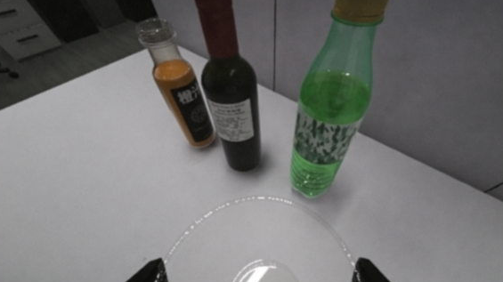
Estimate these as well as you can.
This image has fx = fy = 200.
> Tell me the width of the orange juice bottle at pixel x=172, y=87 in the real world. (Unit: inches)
1.9 in.
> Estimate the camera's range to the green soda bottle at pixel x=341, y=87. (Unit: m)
0.146 m.
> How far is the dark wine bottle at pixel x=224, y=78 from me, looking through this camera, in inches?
7.7 in.
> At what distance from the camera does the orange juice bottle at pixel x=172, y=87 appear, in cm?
25.2 cm.
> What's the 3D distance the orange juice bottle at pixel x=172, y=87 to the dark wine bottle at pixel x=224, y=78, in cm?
9.7 cm.
